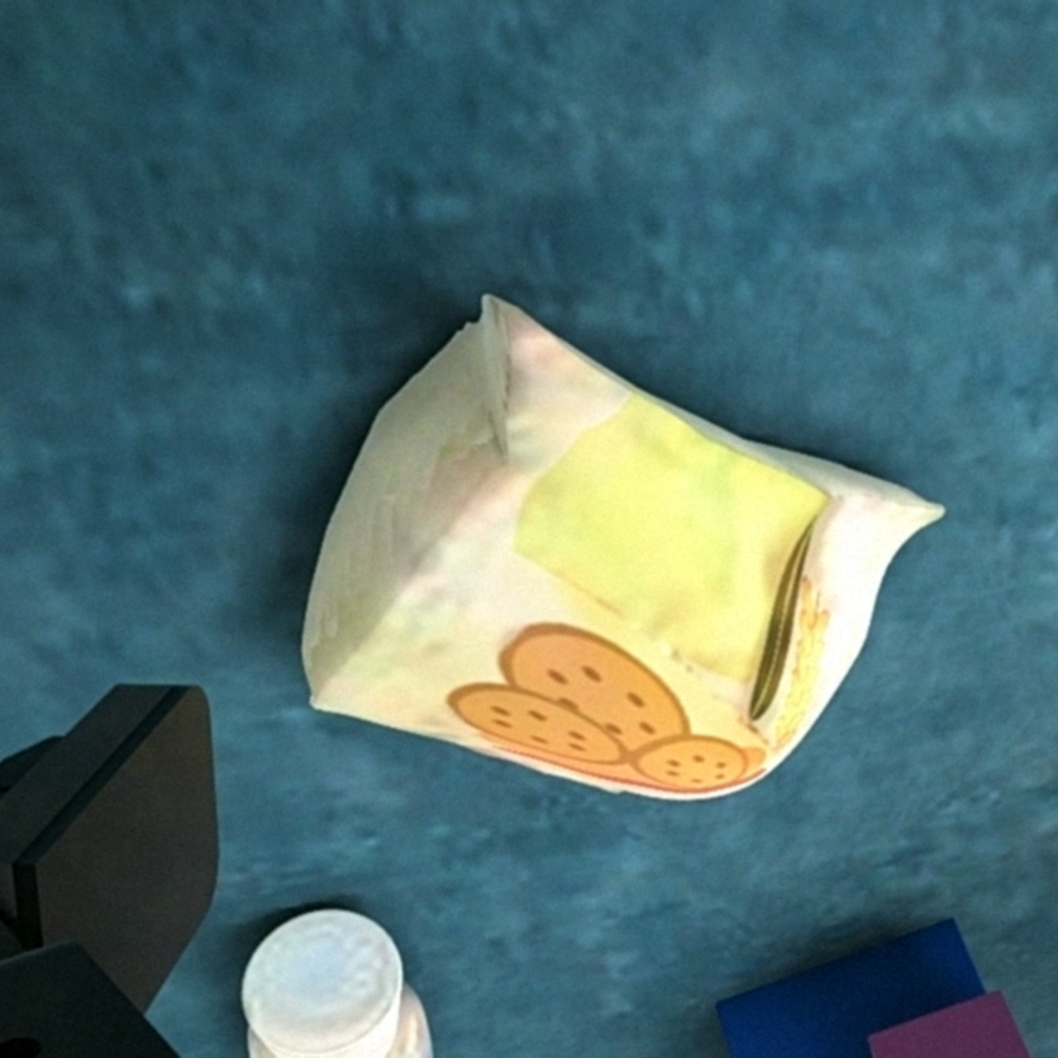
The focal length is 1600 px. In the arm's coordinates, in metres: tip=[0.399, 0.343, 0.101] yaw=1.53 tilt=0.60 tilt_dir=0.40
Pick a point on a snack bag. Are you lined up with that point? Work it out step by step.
Snack bag: at (622, 653)
Going straight down, the gripper lands at: (484, 144)
Error right in the picture ~ 0.009 m
Error up in the picture ~ -0.075 m
Picture right, in the arm's axes = (cos(yaw), sin(yaw)) = (cos(1.53), sin(1.53)) = (0.041, 0.999)
Picture up, in the arm's axes = (-sin(yaw), cos(yaw)) = (-0.999, 0.041)
Move = error right * picture right + error up * picture up = 0.009 * (0.041, 0.999) + (-0.075) * (-0.999, 0.041) = (0.075, 0.006) m
New position = tip + move = (0.399, 0.343) + (0.075, 0.006) = (0.474, 0.349) m
Distance to move = sqrt(0.075**2 + 0.006**2) = 0.075 m
Lined up (within 0.02 m)? 0.075 >= 0.02, so no
